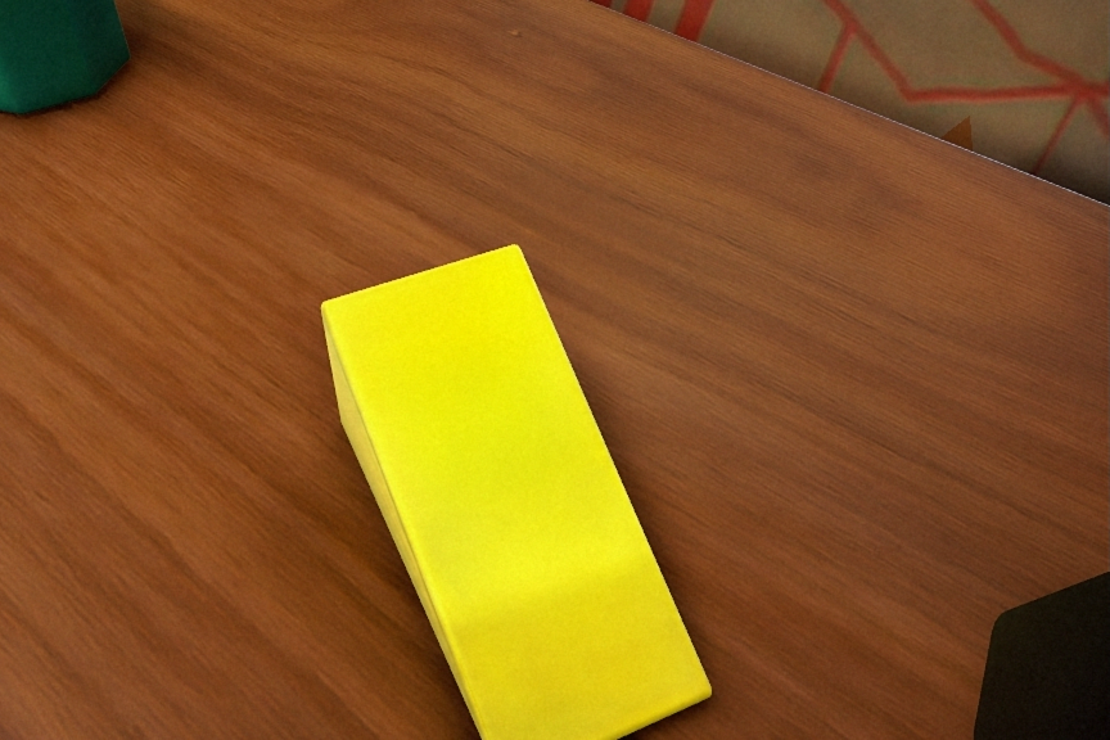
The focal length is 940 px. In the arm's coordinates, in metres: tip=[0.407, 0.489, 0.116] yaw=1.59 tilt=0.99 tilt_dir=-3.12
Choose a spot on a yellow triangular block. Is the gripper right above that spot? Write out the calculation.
Yellow triangular block: pixel (499, 551)
Where the gripper would land: below the picture
Offset right in the picture ≈ 0.004 m
Offset up in the picture ≈ 0.031 m
Picture right, in the arm's axes = (cos(yaw), sin(yaw)) = (cos(1.59), sin(1.59)) = (-0.019, 1.000)
Picture up, in the arm's axes = (-sin(yaw), cos(yaw)) = (-1.000, -0.019)
Move = offset right × picture right + offset up × picture up = 0.004 × (-0.019, 1.000) + 0.031 × (-1.000, -0.019) = (-0.031, 0.003) m
New position = tip + move = (0.407, 0.489) + (-0.031, 0.003) = (0.376, 0.492) m
Distance to move = √((-0.031)² + 0.003²) = 0.031 m
Lined up (within 0.02 m)? 0.031 ≥ 0.02, so no
